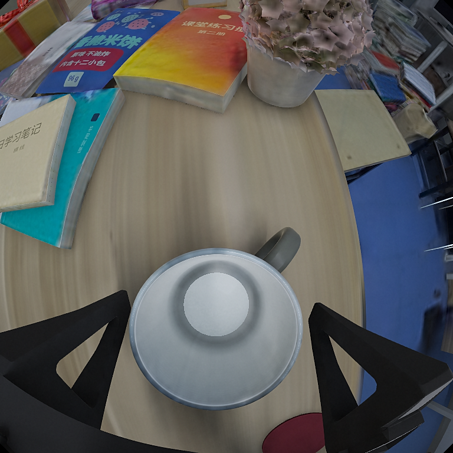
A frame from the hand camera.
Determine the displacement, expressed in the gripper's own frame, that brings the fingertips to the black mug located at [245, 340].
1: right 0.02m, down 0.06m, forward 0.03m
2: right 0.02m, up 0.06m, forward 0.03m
1
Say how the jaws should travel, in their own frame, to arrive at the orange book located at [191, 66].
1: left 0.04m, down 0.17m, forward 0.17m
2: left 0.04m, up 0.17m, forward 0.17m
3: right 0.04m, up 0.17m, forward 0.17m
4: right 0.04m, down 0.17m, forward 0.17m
2
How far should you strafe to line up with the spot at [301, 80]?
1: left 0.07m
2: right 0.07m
2
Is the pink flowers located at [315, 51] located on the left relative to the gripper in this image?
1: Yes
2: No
2
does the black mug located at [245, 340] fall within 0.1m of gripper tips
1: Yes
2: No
1
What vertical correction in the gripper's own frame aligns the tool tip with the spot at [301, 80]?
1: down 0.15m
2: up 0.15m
2
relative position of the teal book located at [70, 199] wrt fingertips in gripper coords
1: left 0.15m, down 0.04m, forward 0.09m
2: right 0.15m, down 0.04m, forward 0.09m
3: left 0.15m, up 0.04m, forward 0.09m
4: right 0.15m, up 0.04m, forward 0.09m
3
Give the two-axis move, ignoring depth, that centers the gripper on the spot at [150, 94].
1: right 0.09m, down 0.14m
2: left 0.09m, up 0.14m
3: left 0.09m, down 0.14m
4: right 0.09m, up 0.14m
2
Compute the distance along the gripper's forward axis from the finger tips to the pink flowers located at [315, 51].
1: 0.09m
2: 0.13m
1
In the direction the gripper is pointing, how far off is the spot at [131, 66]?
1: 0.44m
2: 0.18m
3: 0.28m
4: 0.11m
2
